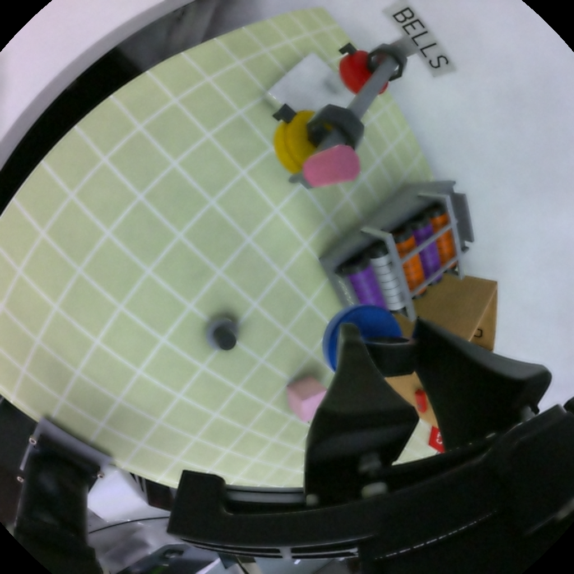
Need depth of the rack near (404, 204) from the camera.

26.8 centimetres

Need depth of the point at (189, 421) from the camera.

22.7 centimetres

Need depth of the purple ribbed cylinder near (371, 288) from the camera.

24.5 centimetres

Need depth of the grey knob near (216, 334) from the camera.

20.8 centimetres

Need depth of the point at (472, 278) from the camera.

31.7 centimetres

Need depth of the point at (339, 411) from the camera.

4.9 centimetres

